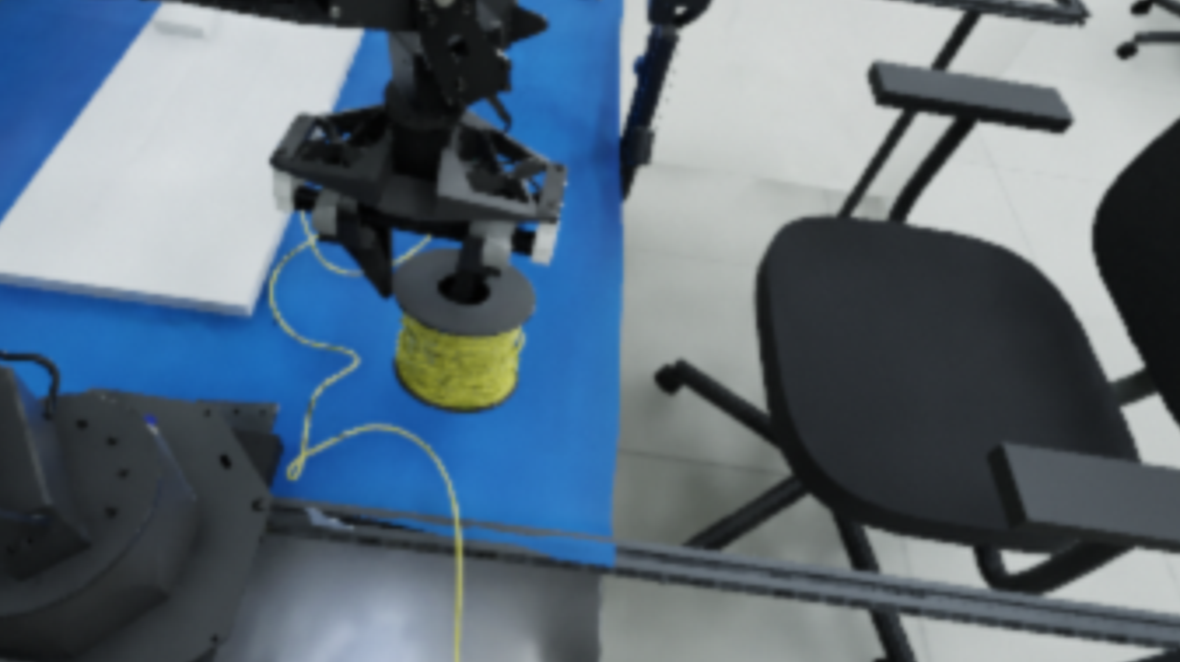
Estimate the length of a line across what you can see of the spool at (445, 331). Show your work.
True size ≈ 7.8 cm
Edge pixels: (400, 331), (520, 331)
Size in the image = 520 - 400 = 120 px
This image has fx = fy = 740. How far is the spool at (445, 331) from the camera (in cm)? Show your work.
Depth = focal length * true size / size in the image = 740 * 7.8 / 120 = 48.1 cm
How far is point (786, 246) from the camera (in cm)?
108.6
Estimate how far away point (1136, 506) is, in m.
0.639
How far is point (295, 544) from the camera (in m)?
0.504
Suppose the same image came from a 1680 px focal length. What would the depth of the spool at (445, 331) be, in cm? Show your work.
Depth = focal length * true size / size in the image = 1680 * 7.8 / 120 = 109.2 cm
